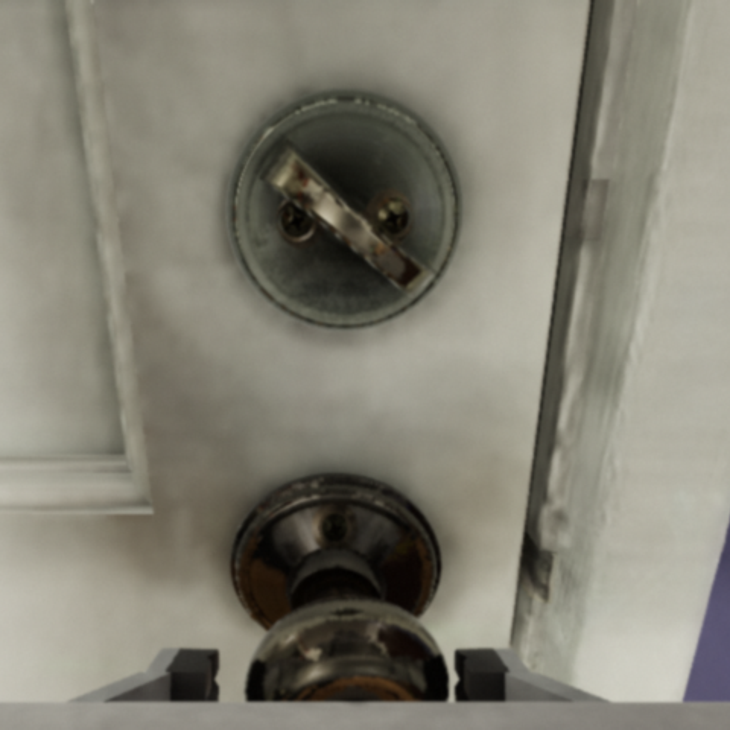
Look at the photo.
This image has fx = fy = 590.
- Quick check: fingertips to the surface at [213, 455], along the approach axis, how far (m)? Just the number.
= 0.025
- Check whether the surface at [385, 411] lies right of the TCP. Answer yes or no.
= yes
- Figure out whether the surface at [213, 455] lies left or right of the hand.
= left
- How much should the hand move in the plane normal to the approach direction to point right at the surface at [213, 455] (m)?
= 0.038 left and 0.056 up
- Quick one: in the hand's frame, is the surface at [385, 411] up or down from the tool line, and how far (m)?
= 0.070 up
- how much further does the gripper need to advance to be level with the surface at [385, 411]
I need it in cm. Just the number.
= 1.8
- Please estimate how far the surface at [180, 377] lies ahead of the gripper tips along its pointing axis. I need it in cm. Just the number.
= 1.4
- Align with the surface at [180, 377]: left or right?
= left
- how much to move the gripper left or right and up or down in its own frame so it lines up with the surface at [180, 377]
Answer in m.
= 0.047 left and 0.080 up
